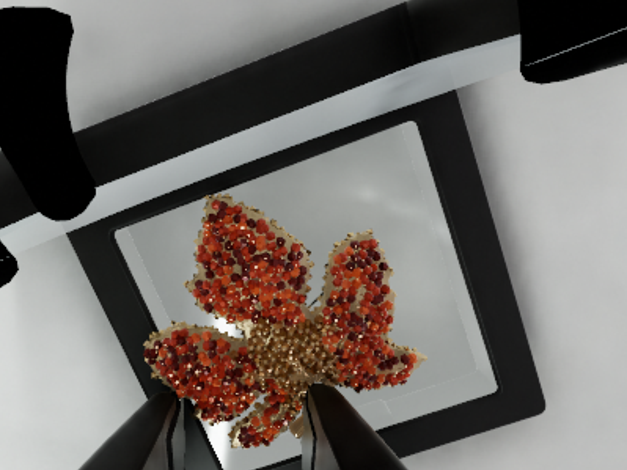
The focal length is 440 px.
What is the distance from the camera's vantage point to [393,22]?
6.5cm

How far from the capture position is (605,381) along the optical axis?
104 mm

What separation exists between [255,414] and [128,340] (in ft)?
0.088

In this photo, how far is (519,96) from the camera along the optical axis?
0.291ft

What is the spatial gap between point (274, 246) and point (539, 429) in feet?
0.247

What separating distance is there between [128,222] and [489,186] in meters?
0.068

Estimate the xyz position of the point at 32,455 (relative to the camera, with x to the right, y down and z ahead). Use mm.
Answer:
(-62, 48, 88)

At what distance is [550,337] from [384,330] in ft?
0.142

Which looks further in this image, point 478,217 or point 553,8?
point 478,217

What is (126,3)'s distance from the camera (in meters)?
0.074

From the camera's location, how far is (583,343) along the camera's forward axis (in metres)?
0.101

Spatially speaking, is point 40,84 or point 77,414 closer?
point 40,84

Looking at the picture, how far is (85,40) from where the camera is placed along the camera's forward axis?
7.4cm

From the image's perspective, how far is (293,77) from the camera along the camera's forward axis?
0.212 ft

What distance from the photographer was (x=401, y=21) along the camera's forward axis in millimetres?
65

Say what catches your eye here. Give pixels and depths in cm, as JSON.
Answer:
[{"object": "orange red brooch", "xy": [260, 266], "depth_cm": 7.1}]

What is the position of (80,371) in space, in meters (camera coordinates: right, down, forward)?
(-0.049, 0.029, 0.086)

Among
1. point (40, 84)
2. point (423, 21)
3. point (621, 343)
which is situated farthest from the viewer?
point (621, 343)
